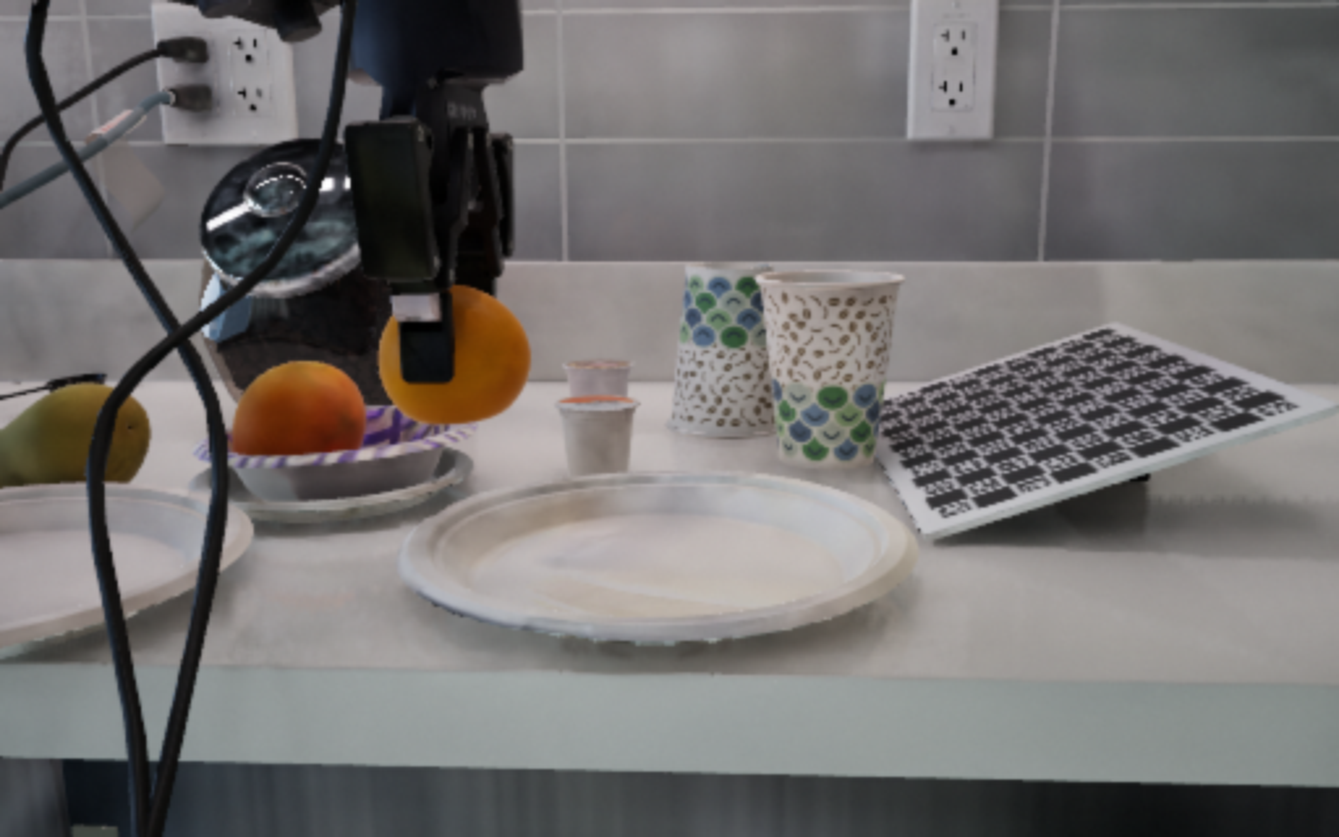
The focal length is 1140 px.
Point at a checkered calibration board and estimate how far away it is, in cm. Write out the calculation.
Position in the image: (1055, 425)
Edges: (889, 478), (1239, 366)
Apparent size = √((1239 − 889)² + (478 − 366)²) = 367 px
Real size ≈ 19.9 cm
Distance from the camera = focal length × real size / apparent size = 1140 × 19.9 / 367 = 61.8 cm
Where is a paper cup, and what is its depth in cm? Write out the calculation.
Position in the image: (832, 417)
Edges: (768, 370), (886, 370)
Apparent size = 886 − 768 = 118 px
Real size ≈ 6.9 cm
Distance from the camera = focal length × real size / apparent size = 1140 × 6.9 / 118 = 66.7 cm
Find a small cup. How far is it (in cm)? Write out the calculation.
Position in the image: (605, 435)
Edges: (562, 435), (632, 435)
Apparent size = 632 − 562 = 70 px
Real size ≈ 4.0 cm
Distance from the camera = focal length × real size / apparent size = 1140 × 4.0 / 70 = 65.1 cm
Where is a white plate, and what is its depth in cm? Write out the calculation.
Position in the image: (689, 587)
Edges: (395, 558), (917, 558)
Apparent size = 917 − 395 = 522 px
Real size ≈ 21.4 cm
Distance from the camera = focal length × real size / apparent size = 1140 × 21.4 / 522 = 46.7 cm
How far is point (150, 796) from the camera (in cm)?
26.6
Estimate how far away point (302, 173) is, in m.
0.758
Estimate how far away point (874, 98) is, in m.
0.934
